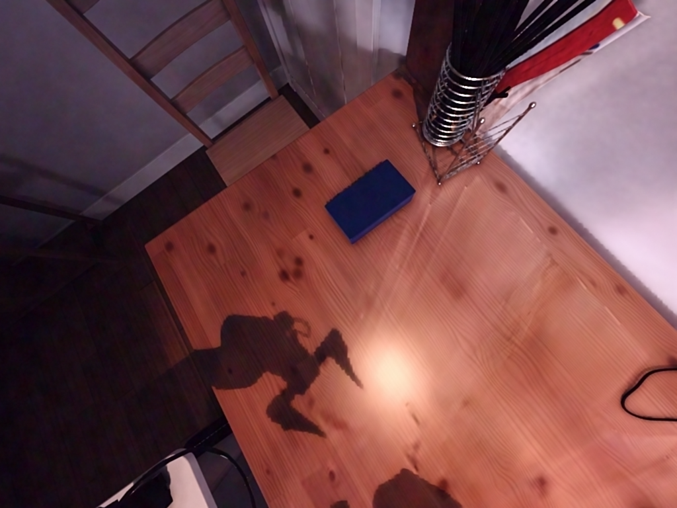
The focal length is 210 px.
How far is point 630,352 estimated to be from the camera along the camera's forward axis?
340 mm

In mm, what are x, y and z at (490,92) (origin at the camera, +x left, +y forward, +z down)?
(-231, 319, -246)

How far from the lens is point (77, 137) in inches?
41.23

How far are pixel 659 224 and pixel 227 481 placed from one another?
3.376 feet

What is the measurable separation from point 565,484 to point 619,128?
52.5 centimetres

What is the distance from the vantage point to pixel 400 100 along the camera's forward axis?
464 mm

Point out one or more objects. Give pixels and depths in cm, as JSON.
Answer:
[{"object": "blue rectangular block", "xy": [367, 205], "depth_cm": 39.1}, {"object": "black chopstick", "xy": [528, 37], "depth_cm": 22.9}, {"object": "chair", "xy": [284, 120], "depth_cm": 85.3}]

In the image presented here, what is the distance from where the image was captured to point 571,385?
1.128 feet

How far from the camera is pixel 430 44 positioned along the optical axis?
1.265 feet

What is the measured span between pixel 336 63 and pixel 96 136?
1.302 m

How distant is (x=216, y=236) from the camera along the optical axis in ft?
1.552

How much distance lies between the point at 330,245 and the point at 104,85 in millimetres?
1401

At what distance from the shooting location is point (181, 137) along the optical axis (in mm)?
1322

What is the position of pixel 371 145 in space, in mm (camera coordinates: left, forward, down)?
(-73, 457, -238)

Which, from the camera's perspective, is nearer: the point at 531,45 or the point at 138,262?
the point at 531,45

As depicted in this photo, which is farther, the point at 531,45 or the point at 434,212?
the point at 434,212

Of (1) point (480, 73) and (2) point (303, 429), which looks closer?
(1) point (480, 73)

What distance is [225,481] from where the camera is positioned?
0.555 m
